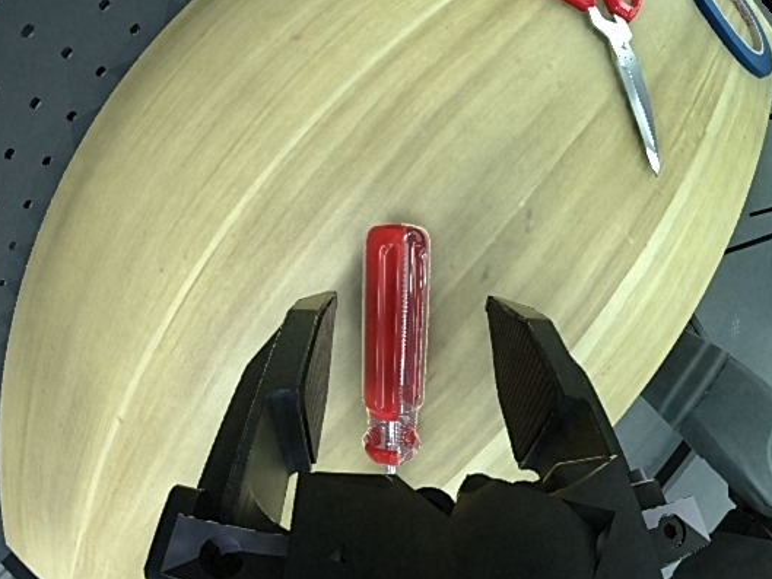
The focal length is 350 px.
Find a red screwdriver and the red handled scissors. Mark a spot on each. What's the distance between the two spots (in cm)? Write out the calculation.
Red screwdriver: at (391, 382), depth ≈ 11.1 cm
Red handled scissors: at (632, 80), depth ≈ 10.1 cm
Gap across the image ≈ 17.4 cm
Depth gap = 11.1 − 10.1 = 1.0 cm
Straight-line distance = √(gap across the image² + depth gap²) = √(17.4² + 1.0²) = 17.4 cm
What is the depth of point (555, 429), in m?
0.065
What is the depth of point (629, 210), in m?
0.121
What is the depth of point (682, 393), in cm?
22.6
